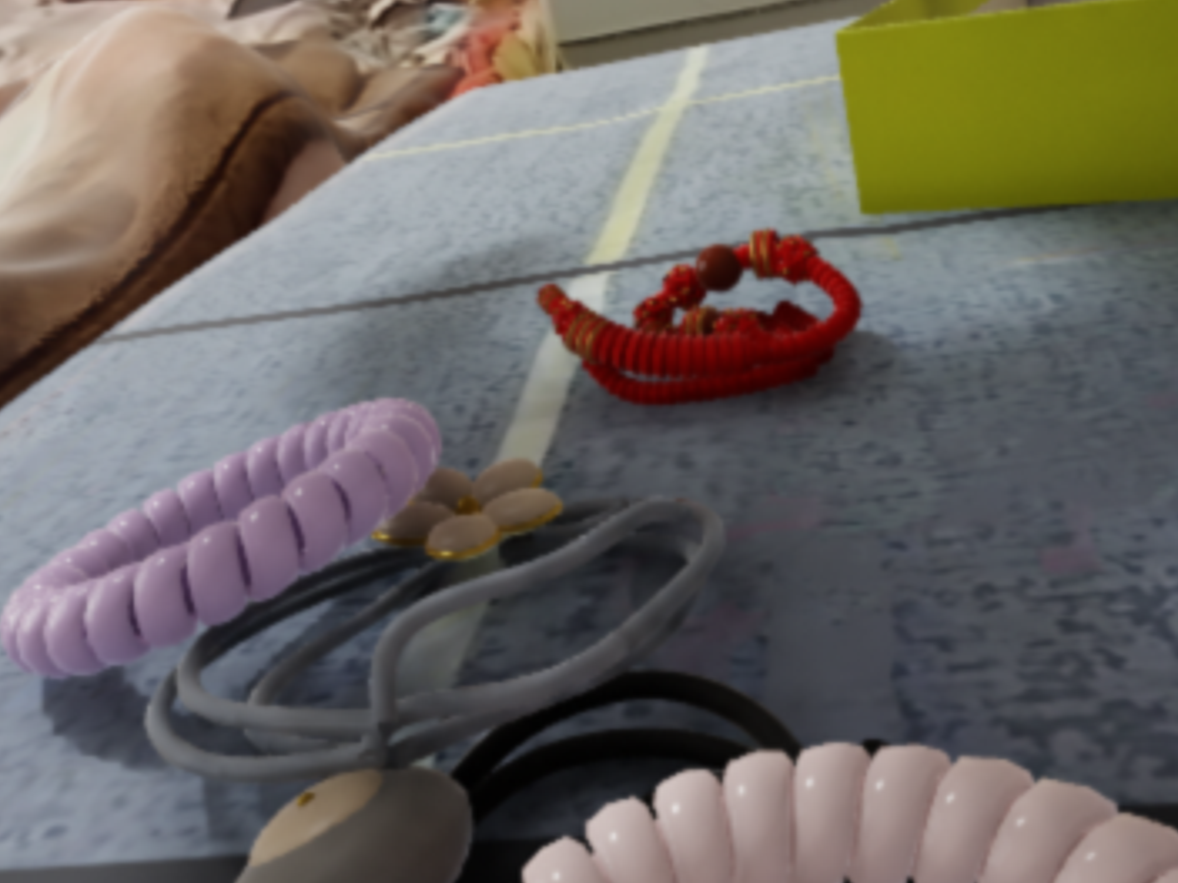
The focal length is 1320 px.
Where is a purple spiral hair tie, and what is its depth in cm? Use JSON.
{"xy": [195, 570], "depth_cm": 12.8}
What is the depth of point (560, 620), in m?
0.14
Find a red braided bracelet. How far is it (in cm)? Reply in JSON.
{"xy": [774, 356], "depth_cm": 18.6}
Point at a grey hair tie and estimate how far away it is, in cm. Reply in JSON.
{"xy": [550, 533], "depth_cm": 14.8}
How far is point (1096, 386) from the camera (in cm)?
16.9
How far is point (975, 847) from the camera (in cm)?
7.9
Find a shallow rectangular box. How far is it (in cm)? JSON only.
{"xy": [1109, 31], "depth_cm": 22.5}
